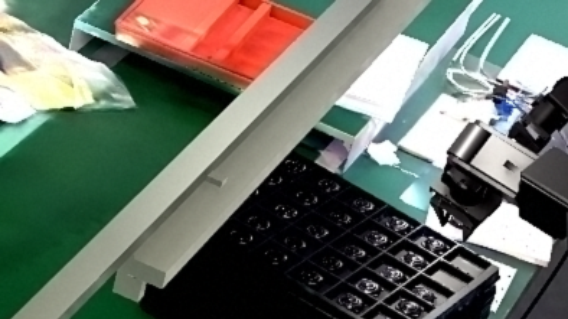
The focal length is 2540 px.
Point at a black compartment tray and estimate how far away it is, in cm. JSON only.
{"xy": [456, 277], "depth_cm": 416.6}
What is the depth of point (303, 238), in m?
4.122
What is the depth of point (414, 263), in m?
4.149
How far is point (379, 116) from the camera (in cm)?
470.6
